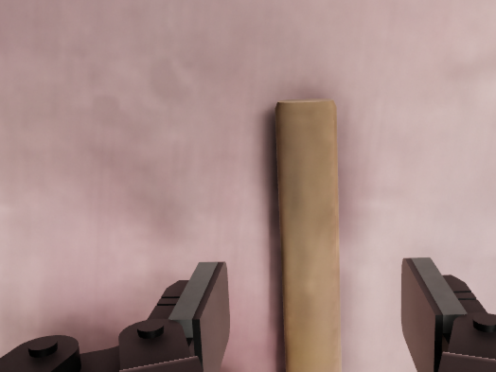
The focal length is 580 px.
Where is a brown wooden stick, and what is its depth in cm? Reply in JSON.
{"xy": [317, 184], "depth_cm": 16.5}
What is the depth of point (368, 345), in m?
0.19
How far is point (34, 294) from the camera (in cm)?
18.8
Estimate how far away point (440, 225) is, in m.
0.18
